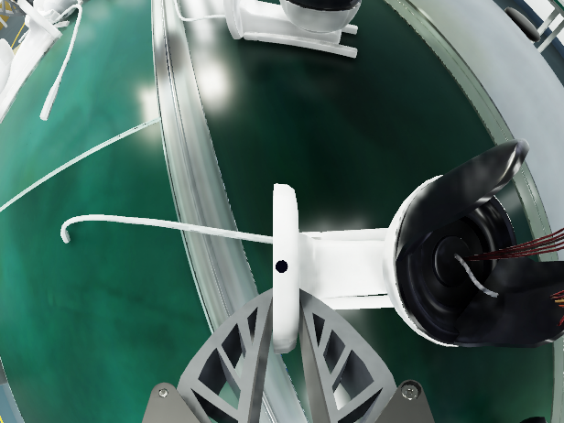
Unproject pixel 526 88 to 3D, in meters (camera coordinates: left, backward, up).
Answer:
(-0.422, -0.272, 0.212)

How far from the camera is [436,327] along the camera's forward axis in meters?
0.097

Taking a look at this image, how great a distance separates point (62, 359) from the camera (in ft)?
0.595

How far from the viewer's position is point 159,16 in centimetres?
29.4

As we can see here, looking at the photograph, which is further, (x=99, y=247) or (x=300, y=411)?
(x=99, y=247)

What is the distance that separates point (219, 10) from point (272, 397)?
473 millimetres

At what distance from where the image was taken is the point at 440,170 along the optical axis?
0.772 ft

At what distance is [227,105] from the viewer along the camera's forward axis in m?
0.251

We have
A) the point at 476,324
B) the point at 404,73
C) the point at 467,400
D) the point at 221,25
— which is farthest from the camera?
the point at 221,25

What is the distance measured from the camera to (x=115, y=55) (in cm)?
27.5

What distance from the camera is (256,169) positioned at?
234 millimetres

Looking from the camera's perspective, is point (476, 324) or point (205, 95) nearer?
point (476, 324)

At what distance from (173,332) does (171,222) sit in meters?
0.110

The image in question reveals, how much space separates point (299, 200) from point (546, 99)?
0.511 m

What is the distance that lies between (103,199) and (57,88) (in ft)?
0.399

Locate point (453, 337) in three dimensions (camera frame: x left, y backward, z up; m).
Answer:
(-0.081, -0.095, -0.059)

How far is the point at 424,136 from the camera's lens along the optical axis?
244 millimetres

